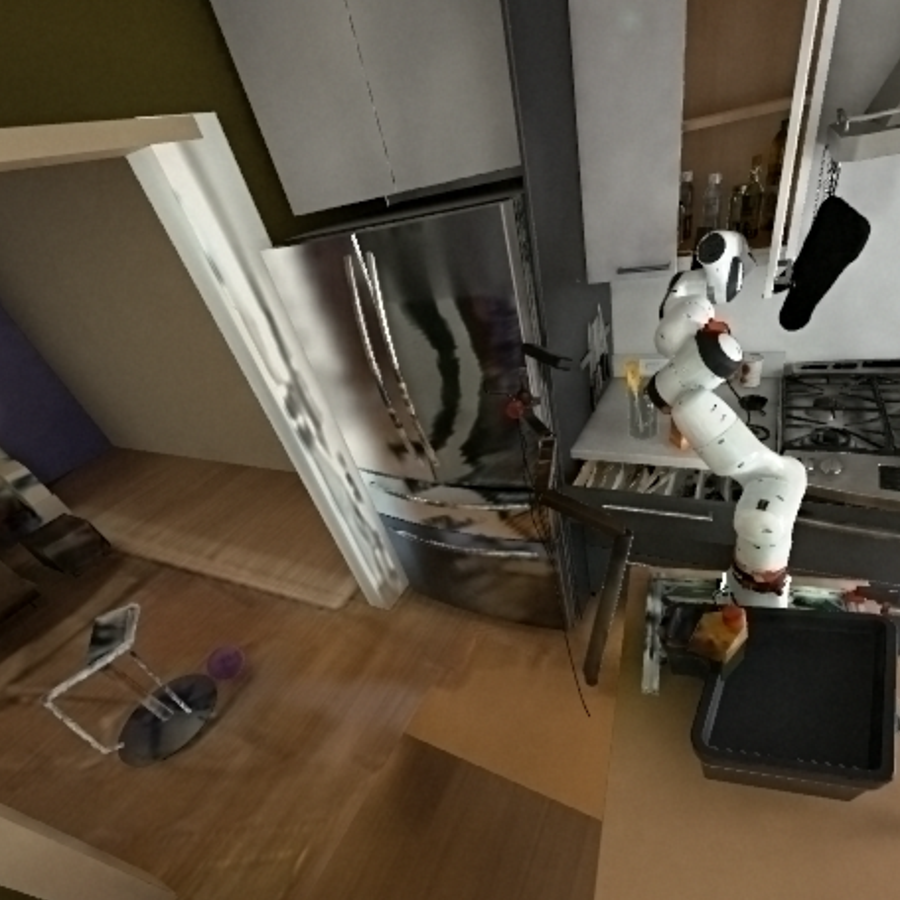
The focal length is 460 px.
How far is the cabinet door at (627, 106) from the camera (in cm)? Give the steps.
True span ~ 30.1 cm
Endpoints: (576, 106), (682, 106)
Span in pixels = 682 - 576 = 106 px
Distance from the camera = focal length * true span / span in pixels = 460 * 30.1 / 106 = 130.6 cm
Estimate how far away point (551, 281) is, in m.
1.39
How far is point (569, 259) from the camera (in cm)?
149.3
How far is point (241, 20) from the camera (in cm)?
134.3
